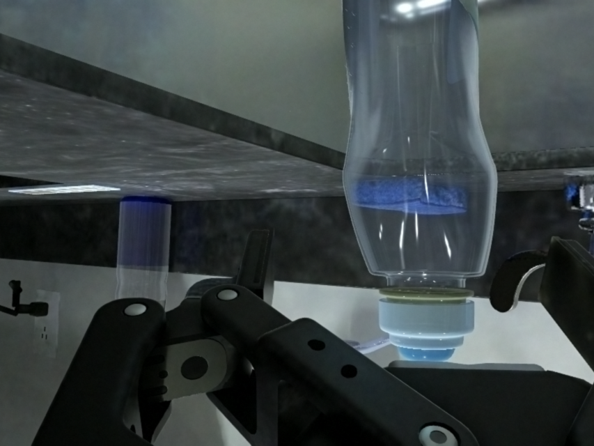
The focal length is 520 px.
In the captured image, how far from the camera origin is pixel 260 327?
103mm

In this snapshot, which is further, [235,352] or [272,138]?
[272,138]

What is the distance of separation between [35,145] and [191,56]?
14.3 cm

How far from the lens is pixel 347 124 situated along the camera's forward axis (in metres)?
0.399

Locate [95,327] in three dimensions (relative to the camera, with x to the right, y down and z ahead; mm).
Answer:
(-40, 21, 103)

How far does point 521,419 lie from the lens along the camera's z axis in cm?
8.5

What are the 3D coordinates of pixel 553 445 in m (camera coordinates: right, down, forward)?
(0.040, 0.035, 0.080)

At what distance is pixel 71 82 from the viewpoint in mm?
212

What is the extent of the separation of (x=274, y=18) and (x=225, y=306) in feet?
0.834

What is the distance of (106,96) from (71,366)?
161 mm

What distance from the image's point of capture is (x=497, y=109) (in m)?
0.371

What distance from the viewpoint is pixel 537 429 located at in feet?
0.271

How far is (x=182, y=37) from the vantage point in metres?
0.262

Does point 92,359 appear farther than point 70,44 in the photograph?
No

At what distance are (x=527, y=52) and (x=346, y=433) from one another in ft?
1.165

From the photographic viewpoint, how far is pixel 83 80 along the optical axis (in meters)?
0.216

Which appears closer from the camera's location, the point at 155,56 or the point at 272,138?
the point at 155,56
